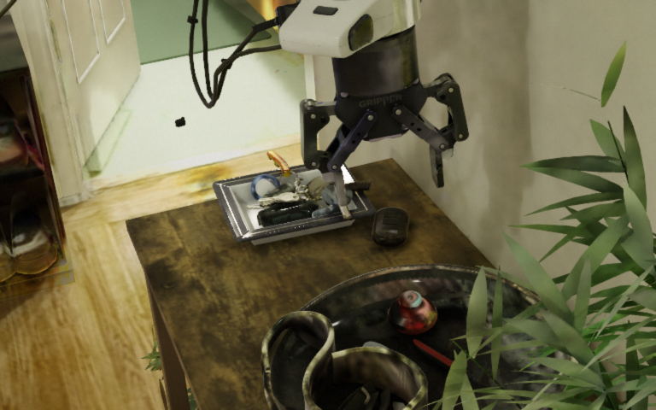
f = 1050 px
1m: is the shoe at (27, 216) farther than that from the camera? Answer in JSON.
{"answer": true}
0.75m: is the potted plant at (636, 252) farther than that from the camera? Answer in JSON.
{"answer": false}
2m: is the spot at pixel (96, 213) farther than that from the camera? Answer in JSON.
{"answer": true}
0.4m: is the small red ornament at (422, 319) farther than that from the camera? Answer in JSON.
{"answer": true}
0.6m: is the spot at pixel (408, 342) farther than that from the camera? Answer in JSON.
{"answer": true}
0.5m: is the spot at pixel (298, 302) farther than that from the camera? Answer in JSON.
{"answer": true}
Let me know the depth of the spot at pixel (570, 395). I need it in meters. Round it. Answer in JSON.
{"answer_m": 0.40}
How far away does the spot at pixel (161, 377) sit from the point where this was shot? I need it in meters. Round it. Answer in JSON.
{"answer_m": 2.18}
